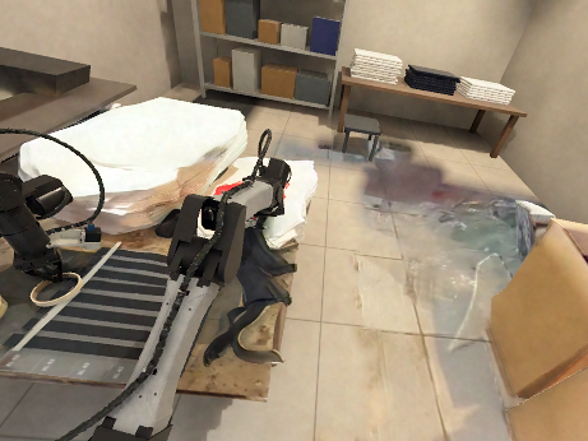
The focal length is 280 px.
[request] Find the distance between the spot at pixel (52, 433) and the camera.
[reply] 83.7 cm
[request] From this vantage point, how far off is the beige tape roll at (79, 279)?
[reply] 72.8 cm
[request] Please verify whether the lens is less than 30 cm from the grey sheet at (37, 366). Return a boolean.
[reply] false
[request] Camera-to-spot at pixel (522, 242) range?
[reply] 108.1 cm
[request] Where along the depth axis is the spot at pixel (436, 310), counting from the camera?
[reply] 115.3 cm
